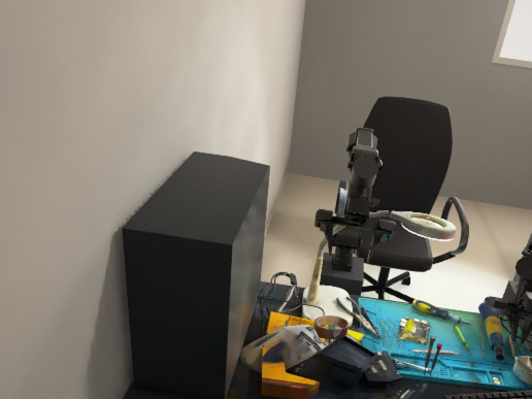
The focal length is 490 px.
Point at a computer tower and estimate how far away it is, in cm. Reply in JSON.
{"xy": [218, 245], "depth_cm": 85.0}
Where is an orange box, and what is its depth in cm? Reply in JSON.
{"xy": [293, 389], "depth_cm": 104.6}
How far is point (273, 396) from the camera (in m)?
1.060
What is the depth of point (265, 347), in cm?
113.9
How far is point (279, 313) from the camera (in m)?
1.273
